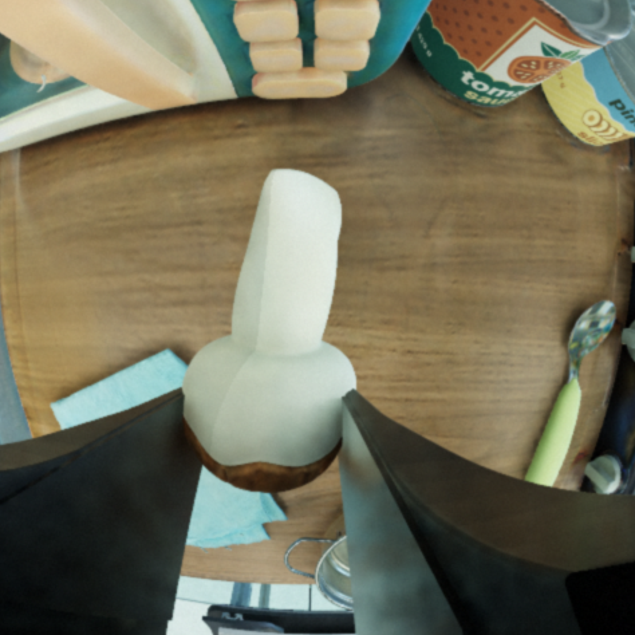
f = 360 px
Query: Quick check: how far is the spoon @ x=568, y=403 from pixel x=346, y=239? Roughly is fine.
Result: 15 cm
Query: Report the depth value at the spoon @ x=568, y=403. Roughly is fine.
Result: 16 cm
Query: From the camera's point of view, is pixel x=622, y=417 or pixel x=327, y=55 farther away?
Result: Pixel x=622, y=417
Query: Estimate the camera's range to pixel x=346, y=239. Roughly is fine.
Result: 16 cm
Query: Identify whichever of pixel x=239, y=298 and pixel x=22, y=217 lies farther from the camera.
Result: Pixel x=22, y=217
Query: camera to pixel x=35, y=148 distance pls
Roughly is fine.
Result: 14 cm
Query: Pixel x=624, y=241 is less than 39 cm from camera, true?
Result: Yep
